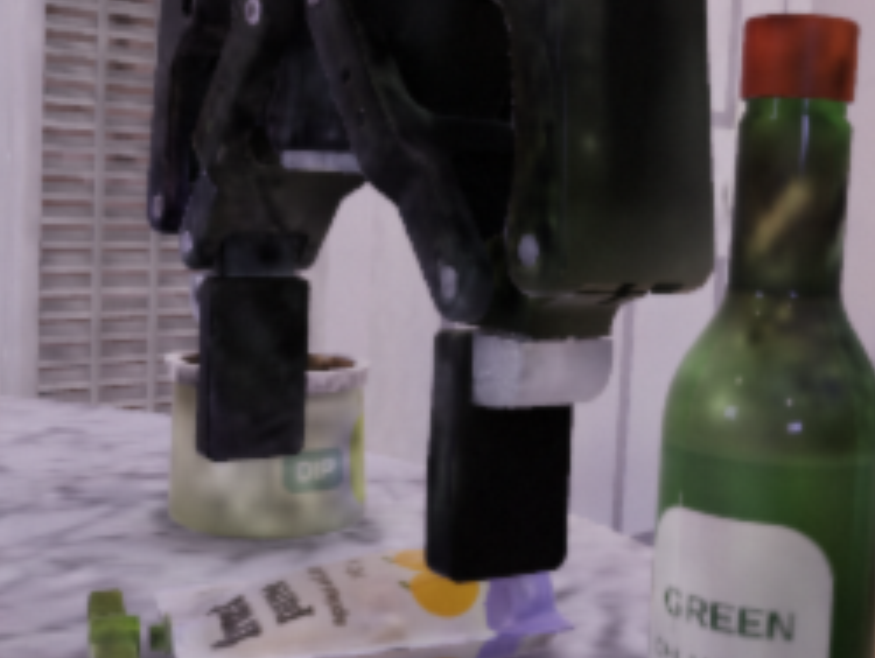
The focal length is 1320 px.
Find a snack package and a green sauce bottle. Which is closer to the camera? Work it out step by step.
Snack package: at (337, 631), depth ≈ 35.0 cm
Green sauce bottle: at (810, 418), depth ≈ 25.9 cm
Compare the depths: 25.9 < 35.0
Closer: green sauce bottle
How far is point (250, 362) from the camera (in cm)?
26.9
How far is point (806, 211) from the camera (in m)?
0.27
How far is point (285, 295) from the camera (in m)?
0.27
